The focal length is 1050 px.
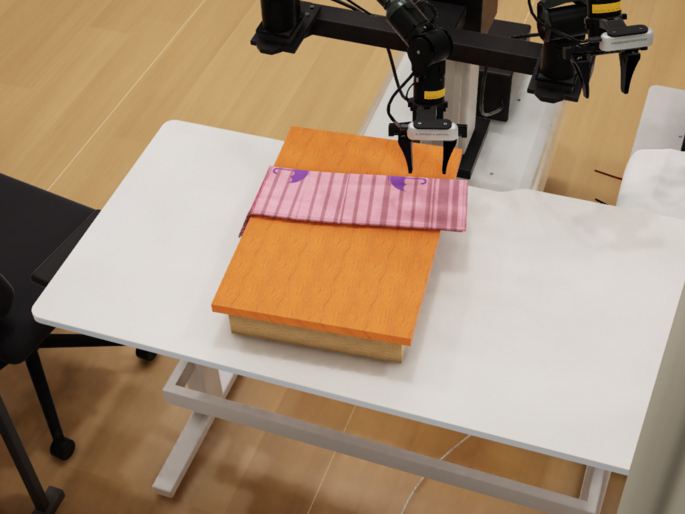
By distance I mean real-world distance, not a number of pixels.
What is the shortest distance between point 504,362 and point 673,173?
3.243 ft

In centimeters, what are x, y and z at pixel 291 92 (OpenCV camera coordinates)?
(-17.8, -57.0, 363.8)

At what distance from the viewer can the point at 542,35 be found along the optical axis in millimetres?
2024

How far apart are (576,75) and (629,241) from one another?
34.9 cm

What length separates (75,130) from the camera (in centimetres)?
353.5

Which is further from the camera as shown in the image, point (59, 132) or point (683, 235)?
point (59, 132)

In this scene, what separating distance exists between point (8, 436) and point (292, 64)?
1.915 m

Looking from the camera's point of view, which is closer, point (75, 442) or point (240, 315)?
point (240, 315)

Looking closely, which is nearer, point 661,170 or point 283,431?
point 283,431

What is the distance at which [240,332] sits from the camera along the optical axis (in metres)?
1.924

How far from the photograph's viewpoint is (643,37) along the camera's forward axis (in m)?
1.738

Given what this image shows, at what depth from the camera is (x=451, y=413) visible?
1792mm

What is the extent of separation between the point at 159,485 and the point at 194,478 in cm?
9.5

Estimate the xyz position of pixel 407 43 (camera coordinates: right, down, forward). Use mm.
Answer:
(115, -380, 1864)

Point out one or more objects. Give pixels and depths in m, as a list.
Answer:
- tea towel (284, 191): 2.038 m
- board (326, 271): 1.898 m

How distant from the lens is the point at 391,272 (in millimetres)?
1891

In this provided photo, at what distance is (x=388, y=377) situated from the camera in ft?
6.070

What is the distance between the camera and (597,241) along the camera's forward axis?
2.062 metres
